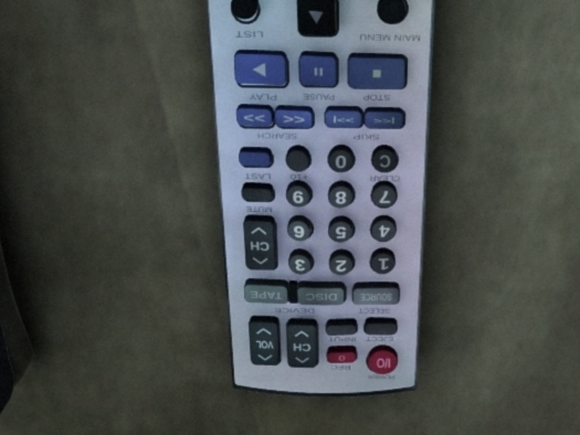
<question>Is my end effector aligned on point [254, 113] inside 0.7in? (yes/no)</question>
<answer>No</answer>
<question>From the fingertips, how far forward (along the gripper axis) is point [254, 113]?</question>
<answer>7.5cm</answer>
